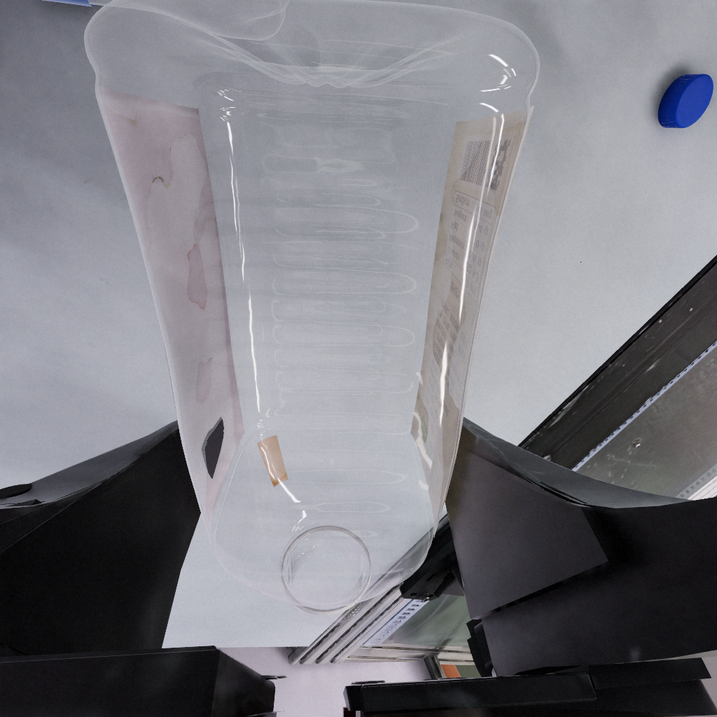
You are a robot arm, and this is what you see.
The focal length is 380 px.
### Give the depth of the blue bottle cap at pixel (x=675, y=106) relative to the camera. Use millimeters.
252mm.

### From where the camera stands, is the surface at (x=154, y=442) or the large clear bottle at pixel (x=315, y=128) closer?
The large clear bottle at pixel (x=315, y=128).

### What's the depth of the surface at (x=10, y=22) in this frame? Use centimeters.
15.2cm.

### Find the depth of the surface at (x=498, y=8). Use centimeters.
20.1cm.

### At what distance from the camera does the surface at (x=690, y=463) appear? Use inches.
24.3in.

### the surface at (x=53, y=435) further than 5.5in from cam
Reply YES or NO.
YES.

